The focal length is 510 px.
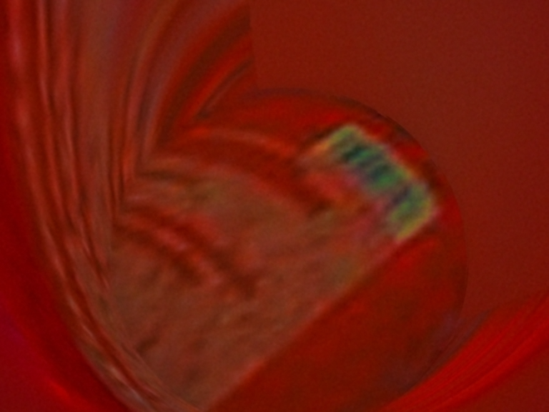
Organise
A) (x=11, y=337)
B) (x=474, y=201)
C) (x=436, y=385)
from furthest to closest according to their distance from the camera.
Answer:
(x=474, y=201) > (x=436, y=385) > (x=11, y=337)

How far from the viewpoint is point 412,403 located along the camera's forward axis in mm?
91

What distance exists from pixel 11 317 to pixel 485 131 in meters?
0.088

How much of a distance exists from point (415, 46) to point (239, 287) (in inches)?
2.50

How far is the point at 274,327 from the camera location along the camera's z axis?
0.362ft

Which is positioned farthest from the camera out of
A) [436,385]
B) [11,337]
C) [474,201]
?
[474,201]

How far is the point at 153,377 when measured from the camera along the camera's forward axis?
0.103 metres

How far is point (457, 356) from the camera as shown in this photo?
0.311 feet

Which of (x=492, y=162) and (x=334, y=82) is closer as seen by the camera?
(x=492, y=162)

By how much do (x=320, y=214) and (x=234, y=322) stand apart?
31 mm

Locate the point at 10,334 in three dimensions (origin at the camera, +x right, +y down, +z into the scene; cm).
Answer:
(-3.2, 1.6, 6.2)

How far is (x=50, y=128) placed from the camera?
9.0cm

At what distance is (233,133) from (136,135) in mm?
24

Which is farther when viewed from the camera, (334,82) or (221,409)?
(334,82)

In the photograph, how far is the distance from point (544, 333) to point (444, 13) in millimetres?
59

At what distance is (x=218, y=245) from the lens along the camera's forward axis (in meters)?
0.117

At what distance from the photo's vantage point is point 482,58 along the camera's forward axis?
0.093 meters

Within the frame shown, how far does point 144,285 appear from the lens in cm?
11.5

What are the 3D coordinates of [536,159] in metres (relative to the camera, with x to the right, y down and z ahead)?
(0.044, -0.008, 0.087)

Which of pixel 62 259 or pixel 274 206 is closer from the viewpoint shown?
pixel 62 259

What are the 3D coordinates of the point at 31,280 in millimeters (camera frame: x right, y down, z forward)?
(-37, 11, 78)

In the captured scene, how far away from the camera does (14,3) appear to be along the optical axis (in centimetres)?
7.5

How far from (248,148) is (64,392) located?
0.077 meters
